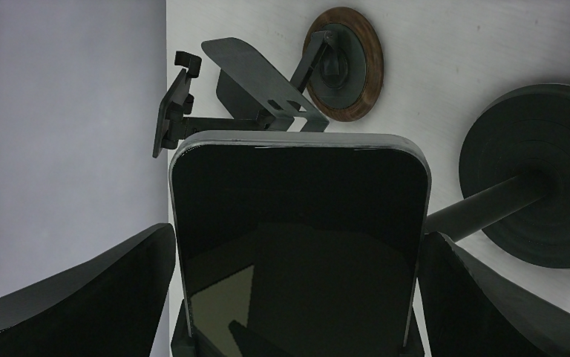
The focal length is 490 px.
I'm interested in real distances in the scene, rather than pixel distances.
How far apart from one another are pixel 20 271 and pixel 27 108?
263mm

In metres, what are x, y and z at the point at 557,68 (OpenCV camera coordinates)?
(0.158, -0.064, 0.285)

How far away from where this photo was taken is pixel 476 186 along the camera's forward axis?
0.326m

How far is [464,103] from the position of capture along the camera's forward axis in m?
0.337

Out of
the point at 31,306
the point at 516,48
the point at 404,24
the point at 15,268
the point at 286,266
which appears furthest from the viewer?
the point at 15,268

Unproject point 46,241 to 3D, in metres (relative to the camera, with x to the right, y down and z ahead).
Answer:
(-0.363, 0.096, 0.748)

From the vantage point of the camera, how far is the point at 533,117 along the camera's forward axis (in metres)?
0.284

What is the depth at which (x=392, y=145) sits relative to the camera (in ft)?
0.413

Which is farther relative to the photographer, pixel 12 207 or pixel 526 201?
pixel 12 207

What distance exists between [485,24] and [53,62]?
537 millimetres

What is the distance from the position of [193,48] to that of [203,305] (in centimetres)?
51.8

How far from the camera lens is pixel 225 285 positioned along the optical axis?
5.94 inches

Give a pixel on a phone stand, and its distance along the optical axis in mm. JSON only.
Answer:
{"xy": [343, 46], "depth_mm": 403}

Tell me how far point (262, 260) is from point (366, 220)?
3.3 cm

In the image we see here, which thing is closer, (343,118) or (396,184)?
(396,184)

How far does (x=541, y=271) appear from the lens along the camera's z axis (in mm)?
322

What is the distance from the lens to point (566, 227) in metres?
0.284

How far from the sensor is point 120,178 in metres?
0.776
